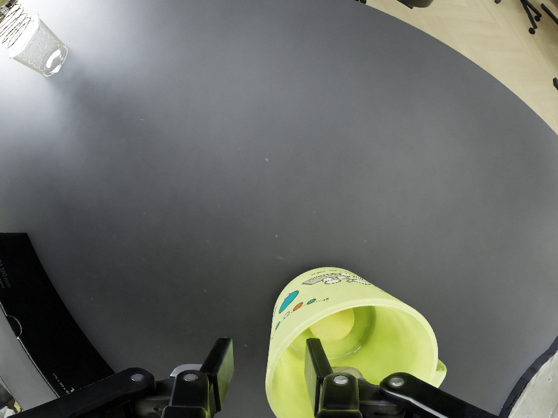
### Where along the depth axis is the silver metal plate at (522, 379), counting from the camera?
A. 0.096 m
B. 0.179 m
B. 0.179 m

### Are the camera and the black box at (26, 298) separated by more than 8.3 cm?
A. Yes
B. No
A. Yes

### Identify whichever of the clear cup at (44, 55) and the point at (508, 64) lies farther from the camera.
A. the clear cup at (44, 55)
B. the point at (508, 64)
B. the point at (508, 64)

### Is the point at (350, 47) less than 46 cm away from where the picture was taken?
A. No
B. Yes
B. Yes

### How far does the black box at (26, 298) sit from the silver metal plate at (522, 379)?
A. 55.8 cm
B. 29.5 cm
A. 55.8 cm

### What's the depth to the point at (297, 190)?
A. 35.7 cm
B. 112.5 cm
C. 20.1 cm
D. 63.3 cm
C. 20.1 cm

